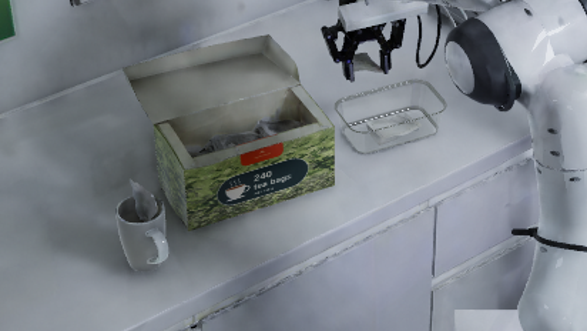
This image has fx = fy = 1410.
Q1. Depth of the clear food box seen at (398, 97) from the viewer? Round it.
A1. about 8 feet

Q2. Does the width of the tea box seen at (188, 100) exceed 0.6 feet?
A2. yes

